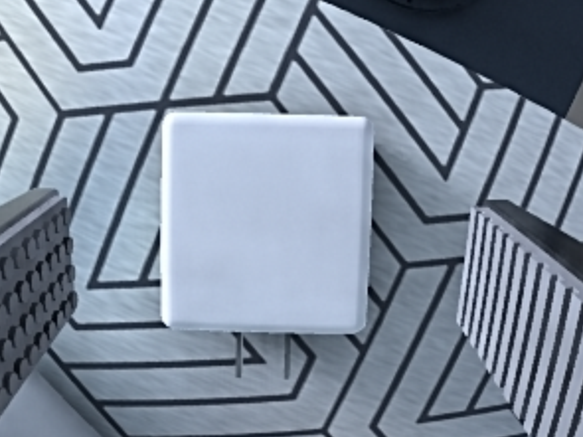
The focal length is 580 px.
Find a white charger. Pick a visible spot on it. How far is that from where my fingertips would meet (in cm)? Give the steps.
Where the fingertips would meet: pixel (270, 250), depth: about 10.4 cm
White charger: pixel (281, 263), depth: about 13.2 cm
Ahead = object depth - fingertip depth = 13.2 - 10.4 = 2.8 cm
Right of the fingertips: about 0.2 cm
Down from the fingertips: about 0.7 cm
Straight-line distance = sqrt(ahead^2 + right^2 + down^2) = sqrt(2.8^2 + 0.2^2 + 0.7^2) = 2.9 cm
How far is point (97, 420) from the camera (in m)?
0.163
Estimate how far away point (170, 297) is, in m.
0.132
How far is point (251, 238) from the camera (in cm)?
13.2
